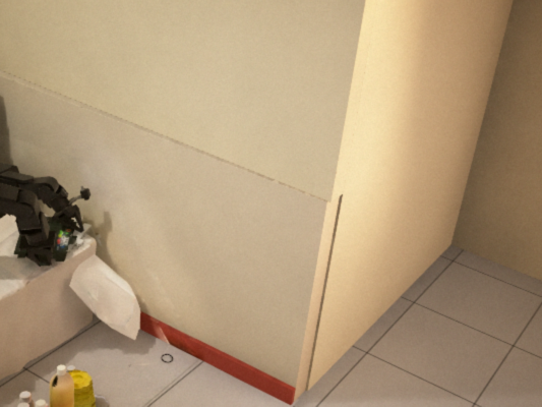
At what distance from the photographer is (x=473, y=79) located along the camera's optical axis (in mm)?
3118

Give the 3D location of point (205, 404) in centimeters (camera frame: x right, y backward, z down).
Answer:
(-20.1, -265.5, 62.0)

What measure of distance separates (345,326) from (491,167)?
1058 millimetres

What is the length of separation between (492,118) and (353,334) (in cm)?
108.3

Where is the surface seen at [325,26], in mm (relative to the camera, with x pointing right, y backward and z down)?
(140, -2181, -449)

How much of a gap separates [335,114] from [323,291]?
59.4 centimetres

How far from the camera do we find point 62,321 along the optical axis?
2.789 meters

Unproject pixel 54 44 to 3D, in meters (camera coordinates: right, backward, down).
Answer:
(-0.686, -2.735, -0.504)

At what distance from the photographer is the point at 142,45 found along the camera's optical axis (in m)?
2.536

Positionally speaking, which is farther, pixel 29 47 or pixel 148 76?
pixel 29 47

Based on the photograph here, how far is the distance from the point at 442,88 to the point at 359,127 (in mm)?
624

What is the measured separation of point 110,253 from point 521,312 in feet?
5.193

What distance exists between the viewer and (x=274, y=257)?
8.314 feet

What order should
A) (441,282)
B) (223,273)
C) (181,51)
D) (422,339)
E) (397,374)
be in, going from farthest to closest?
(441,282) → (422,339) → (397,374) → (223,273) → (181,51)

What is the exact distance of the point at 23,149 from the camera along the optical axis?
9.672ft

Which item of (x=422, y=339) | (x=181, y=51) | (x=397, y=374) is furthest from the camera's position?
(x=422, y=339)

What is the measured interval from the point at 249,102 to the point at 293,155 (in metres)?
0.193

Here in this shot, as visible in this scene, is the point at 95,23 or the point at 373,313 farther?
the point at 373,313

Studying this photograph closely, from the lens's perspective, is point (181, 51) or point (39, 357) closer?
point (181, 51)

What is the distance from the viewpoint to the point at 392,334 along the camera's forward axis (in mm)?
3087

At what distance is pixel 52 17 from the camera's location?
8.853 ft

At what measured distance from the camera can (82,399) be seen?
2.536 m

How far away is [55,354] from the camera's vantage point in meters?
2.778
